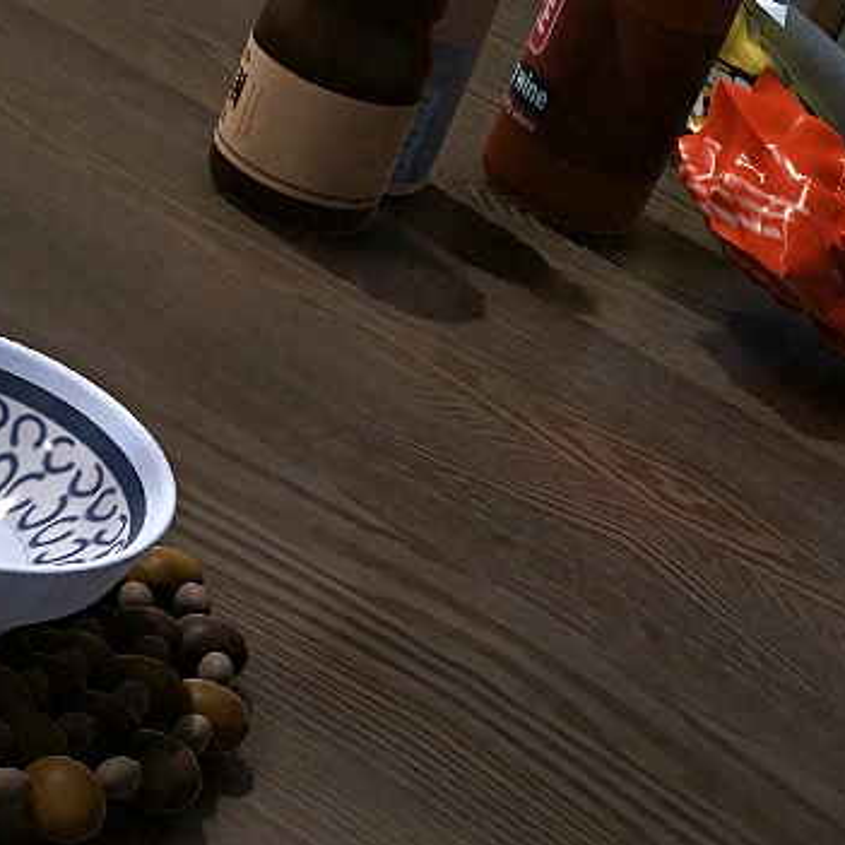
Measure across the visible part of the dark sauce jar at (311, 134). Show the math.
Physical size ≈ 7.5 cm
Endpoints: (279, 223), (357, 7)
Size in pixels = √((357 − 279)² + (223 − 7)²) = 230 px
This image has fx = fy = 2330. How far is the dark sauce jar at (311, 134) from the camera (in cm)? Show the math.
Distance from the camera = focal length × physical size / size in pixels = 2330 × 7.5 / 230 = 76.0 cm
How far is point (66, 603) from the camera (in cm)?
46.5
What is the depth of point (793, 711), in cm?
62.3
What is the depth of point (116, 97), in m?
0.815
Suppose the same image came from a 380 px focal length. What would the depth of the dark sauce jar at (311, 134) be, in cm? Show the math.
Distance from the camera = focal length × physical size / size in pixels = 380 × 7.5 / 230 = 12.4 cm
